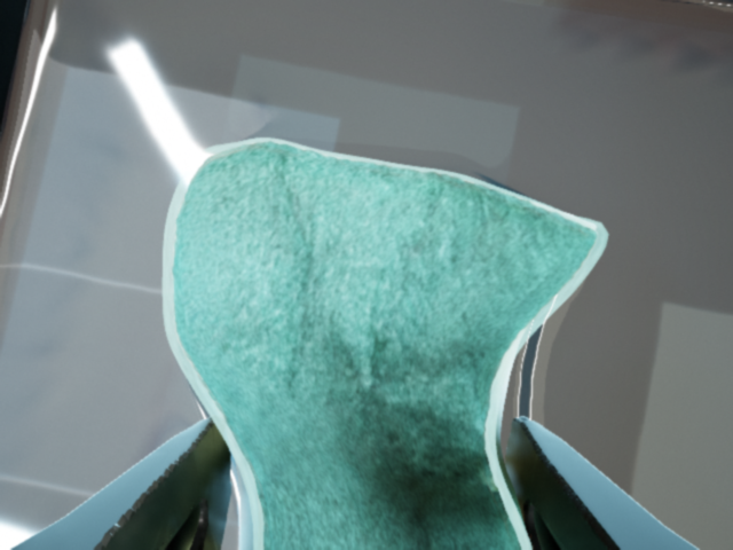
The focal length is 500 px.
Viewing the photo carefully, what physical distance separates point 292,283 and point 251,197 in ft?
0.05

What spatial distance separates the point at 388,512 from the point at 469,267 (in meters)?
0.04

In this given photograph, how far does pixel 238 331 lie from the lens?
0.250ft

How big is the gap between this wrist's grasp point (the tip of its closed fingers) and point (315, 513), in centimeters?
2.3

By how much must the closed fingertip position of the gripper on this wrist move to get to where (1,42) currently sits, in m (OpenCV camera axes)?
(-0.075, -0.081, 0.004)

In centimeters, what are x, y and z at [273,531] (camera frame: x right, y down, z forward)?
(-1.5, 4.0, 7.8)

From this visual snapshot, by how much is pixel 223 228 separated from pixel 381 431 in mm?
40

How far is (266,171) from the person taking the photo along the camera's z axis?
77 millimetres

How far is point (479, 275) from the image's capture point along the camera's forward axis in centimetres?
7.6

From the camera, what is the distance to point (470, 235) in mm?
76

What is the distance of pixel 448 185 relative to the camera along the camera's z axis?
77mm

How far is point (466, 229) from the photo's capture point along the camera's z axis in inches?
2.97

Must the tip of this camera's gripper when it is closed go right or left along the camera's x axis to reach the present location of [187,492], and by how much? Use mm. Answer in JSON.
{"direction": "left", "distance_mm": 27}

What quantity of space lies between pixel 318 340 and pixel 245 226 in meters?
0.02

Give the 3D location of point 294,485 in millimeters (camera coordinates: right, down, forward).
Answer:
(-11, 33, 78)

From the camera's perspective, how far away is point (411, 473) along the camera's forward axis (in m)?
0.08

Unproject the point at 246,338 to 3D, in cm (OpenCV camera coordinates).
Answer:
(-1.8, 1.0, 7.6)

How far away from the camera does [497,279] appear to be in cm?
7.5

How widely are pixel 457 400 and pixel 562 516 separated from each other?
0.068 feet

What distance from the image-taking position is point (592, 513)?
0.204 ft

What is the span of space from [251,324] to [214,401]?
15 mm
